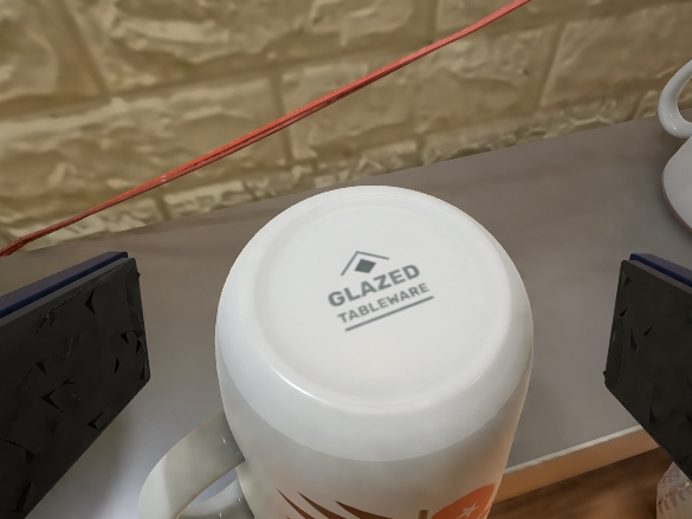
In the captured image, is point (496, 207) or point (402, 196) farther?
point (496, 207)

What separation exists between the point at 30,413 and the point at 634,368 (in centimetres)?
9.1

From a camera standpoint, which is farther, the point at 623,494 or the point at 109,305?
the point at 623,494

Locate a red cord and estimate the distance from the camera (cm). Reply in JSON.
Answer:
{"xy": [185, 170], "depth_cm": 18.9}

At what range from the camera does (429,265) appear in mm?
86

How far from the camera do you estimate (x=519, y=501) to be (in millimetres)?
225

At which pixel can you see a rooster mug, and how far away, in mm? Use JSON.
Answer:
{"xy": [434, 352], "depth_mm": 75}

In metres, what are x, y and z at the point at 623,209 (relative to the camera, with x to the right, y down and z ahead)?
(0.127, -0.023, 0.215)

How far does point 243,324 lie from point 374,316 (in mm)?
22

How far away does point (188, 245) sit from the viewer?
0.683ft

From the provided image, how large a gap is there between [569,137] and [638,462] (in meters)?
0.167

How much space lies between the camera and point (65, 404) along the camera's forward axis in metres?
0.069

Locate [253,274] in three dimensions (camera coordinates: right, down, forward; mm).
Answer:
(-16, 3, 84)

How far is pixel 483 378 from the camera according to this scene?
7.2 centimetres

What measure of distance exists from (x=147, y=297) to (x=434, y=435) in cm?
15.4

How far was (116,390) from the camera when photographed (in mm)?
83

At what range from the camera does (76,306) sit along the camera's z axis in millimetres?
72

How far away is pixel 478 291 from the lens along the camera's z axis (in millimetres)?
82
